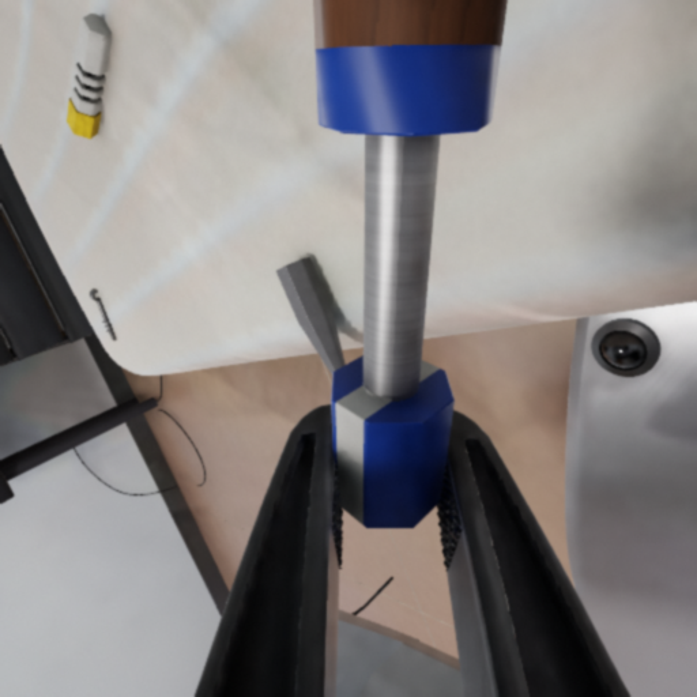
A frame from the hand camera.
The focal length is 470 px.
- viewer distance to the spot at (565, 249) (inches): 6.4
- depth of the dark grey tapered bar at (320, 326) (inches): 9.8
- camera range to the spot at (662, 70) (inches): 4.9
